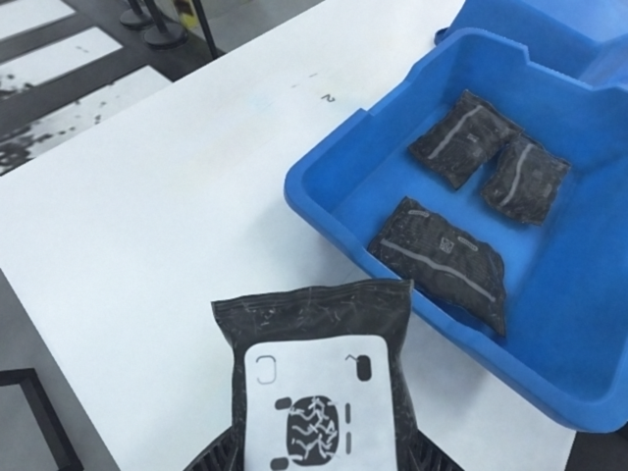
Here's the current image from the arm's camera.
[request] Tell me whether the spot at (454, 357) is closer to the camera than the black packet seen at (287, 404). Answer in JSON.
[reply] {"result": false}
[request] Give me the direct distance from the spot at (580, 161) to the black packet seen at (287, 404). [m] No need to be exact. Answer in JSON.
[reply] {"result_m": 0.40}
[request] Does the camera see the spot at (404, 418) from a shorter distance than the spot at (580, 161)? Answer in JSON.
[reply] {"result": true}
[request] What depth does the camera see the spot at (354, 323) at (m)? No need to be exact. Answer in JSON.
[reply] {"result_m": 0.10}
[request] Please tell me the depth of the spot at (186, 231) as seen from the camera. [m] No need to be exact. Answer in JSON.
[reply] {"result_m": 0.24}
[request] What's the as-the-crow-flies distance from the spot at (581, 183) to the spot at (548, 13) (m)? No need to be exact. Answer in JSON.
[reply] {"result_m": 0.22}
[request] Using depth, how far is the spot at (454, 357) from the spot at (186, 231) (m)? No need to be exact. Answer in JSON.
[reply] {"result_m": 0.28}
